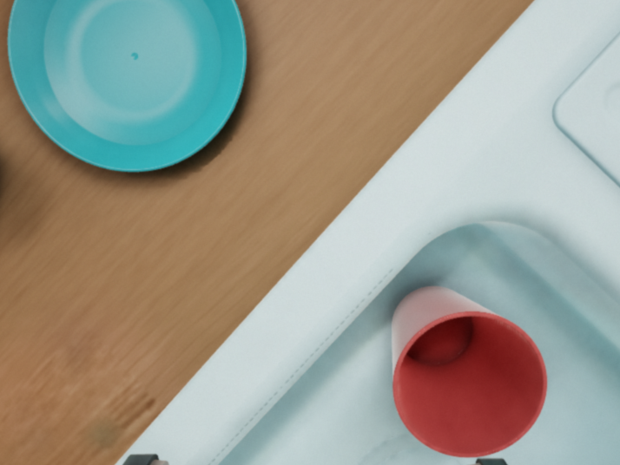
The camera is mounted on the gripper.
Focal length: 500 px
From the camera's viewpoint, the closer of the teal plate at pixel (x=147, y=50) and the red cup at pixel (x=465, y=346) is the red cup.
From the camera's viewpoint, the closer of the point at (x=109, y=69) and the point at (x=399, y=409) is the point at (x=399, y=409).
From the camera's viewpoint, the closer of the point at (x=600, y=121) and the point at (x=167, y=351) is the point at (x=600, y=121).
